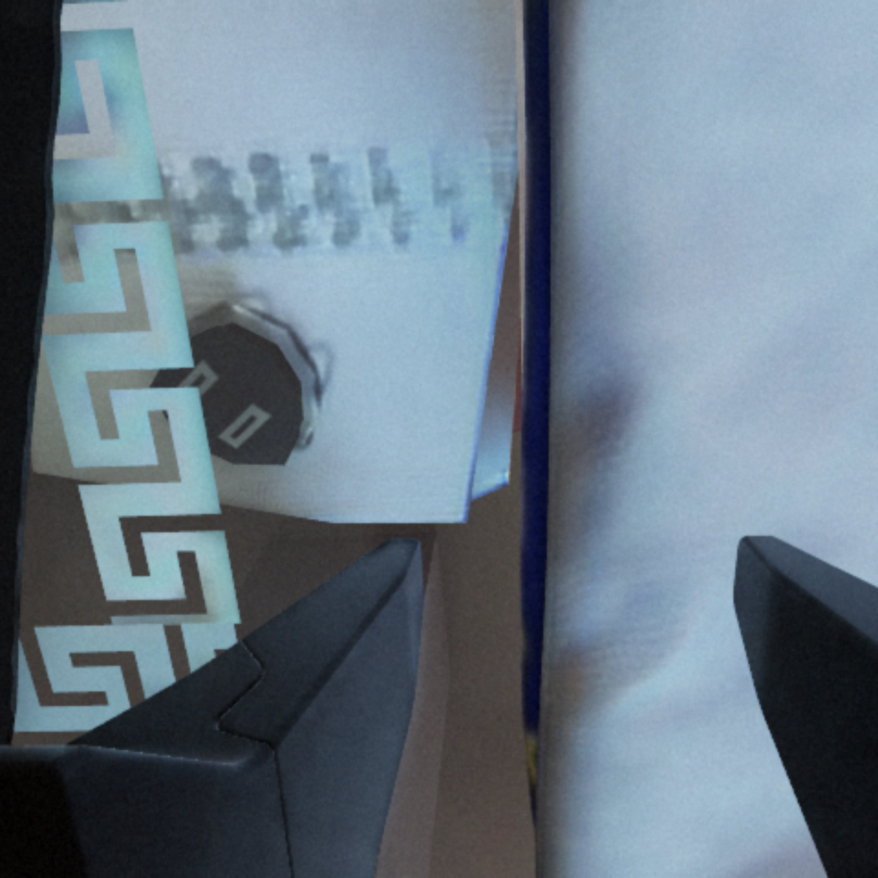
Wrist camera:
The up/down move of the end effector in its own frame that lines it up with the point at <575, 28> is 0.068 meters up.
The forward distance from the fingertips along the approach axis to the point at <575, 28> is 0.028 meters.
